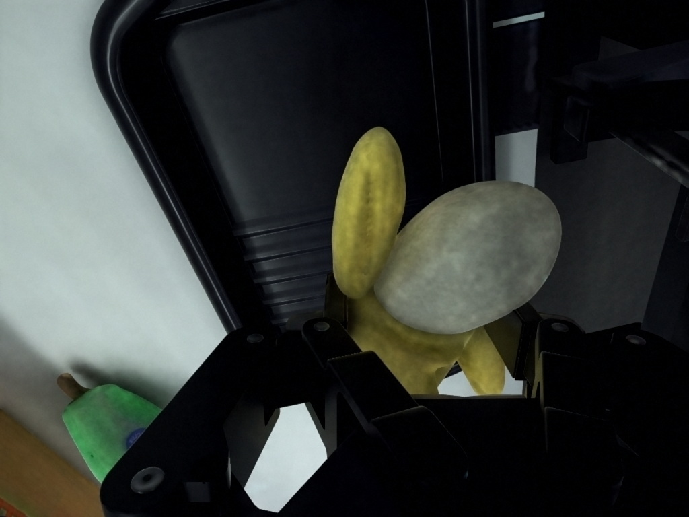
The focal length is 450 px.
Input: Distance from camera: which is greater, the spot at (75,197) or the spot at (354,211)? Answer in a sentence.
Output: Between the spot at (354,211) and the spot at (75,197), the one that lies farther from the camera is the spot at (75,197).
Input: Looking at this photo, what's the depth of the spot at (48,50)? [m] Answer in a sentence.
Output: The spot at (48,50) appears at a camera distance of 0.191 m.
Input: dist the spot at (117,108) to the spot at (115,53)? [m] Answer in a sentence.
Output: The segment joining the spot at (117,108) and the spot at (115,53) has a length of 0.021 m.
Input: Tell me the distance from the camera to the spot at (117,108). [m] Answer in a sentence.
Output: The spot at (117,108) is at a depth of 0.176 m.
